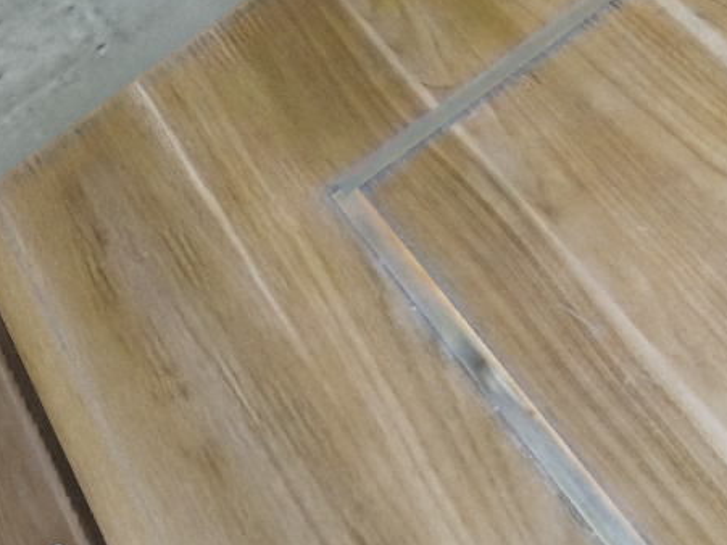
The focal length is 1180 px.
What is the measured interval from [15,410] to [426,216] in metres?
0.38

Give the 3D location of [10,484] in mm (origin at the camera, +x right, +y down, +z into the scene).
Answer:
(-269, 163, 928)

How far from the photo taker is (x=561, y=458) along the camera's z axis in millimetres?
679

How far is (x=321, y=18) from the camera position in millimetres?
947

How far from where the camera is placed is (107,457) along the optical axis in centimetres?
80.6

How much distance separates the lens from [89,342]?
2.834 feet

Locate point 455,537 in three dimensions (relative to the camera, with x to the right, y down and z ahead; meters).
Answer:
(0.054, 0.155, 0.680)

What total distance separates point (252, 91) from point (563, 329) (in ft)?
1.13

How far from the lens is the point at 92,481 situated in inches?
31.49

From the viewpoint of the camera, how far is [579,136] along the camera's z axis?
79.4 cm

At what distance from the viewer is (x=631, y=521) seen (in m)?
0.64

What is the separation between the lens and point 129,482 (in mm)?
788

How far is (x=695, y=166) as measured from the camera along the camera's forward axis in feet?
2.45

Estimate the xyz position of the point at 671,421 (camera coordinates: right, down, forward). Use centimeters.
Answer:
(17.8, 8.6, 66.5)
